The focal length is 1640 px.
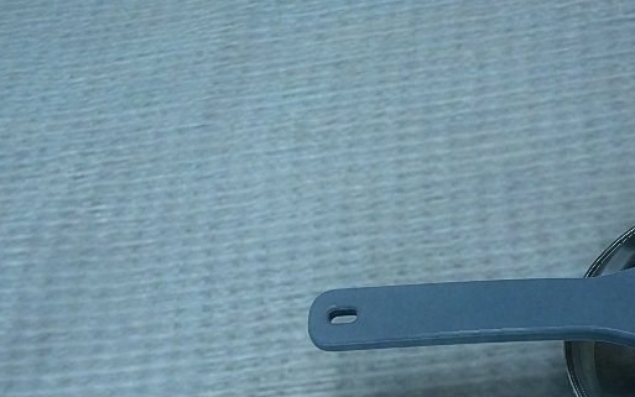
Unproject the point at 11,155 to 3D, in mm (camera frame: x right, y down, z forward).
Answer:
(-139, -20, 745)

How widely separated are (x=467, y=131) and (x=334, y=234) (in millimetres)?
74

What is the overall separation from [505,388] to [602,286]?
0.055 m

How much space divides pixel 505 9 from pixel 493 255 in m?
0.152

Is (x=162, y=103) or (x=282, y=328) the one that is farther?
(x=162, y=103)

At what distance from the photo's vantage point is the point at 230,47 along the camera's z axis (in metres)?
0.766

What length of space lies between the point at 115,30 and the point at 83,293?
6.93 inches

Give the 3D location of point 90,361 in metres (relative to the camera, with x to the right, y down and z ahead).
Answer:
(-0.088, 0.064, 0.641)

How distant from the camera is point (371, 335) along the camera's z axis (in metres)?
0.557

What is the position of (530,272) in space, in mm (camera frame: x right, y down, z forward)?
(80, 28, 621)

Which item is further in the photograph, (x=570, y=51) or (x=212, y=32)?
(x=212, y=32)

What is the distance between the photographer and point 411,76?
0.720 meters

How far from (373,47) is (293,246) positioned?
123 mm

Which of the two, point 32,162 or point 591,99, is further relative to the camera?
point 32,162

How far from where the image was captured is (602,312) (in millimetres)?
549

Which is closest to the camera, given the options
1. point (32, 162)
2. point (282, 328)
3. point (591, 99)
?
point (282, 328)

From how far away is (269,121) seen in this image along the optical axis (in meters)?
0.720

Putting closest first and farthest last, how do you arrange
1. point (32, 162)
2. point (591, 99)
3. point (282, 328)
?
point (282, 328) → point (591, 99) → point (32, 162)

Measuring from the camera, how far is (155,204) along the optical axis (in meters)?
0.699

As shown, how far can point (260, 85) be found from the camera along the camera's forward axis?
0.740 metres

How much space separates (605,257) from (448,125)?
12.0cm

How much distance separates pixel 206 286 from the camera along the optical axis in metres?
0.657

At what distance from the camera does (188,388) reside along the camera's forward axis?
619mm
